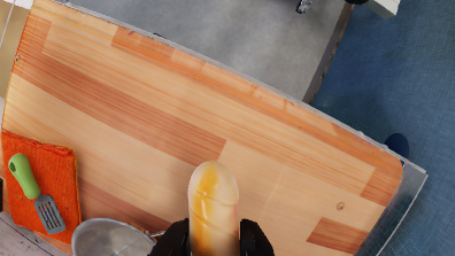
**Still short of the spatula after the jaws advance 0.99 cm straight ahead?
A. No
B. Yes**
B

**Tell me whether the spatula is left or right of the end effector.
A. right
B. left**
B

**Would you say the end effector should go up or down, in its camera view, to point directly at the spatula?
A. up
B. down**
A

